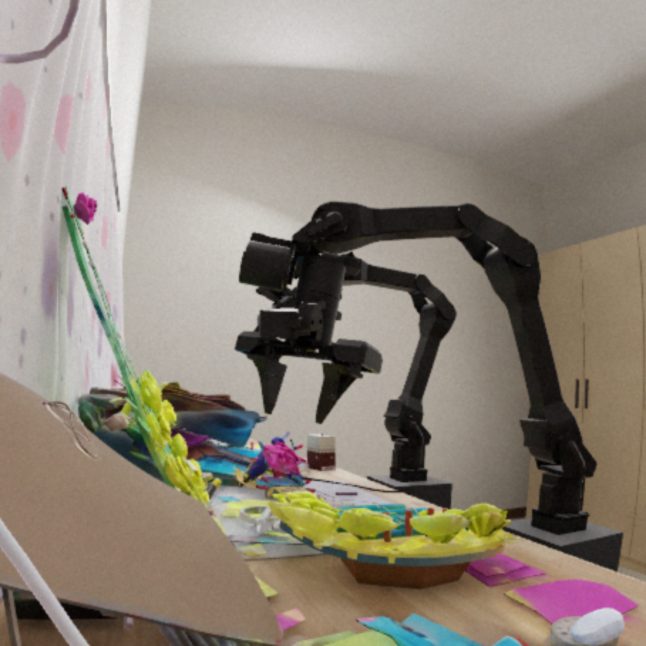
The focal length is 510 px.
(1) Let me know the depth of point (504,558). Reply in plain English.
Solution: The camera is 49.8 centimetres from point (504,558).
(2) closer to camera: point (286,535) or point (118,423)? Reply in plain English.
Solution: Point (286,535) is closest.
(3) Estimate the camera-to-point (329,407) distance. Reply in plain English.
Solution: Point (329,407) sits about 60.0 centimetres away.
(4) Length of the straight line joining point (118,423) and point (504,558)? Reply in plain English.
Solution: I'd say 65.2 centimetres.
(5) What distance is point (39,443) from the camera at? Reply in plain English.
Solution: 31.0 centimetres or so.
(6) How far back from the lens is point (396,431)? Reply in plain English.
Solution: Close to 105.2 centimetres.
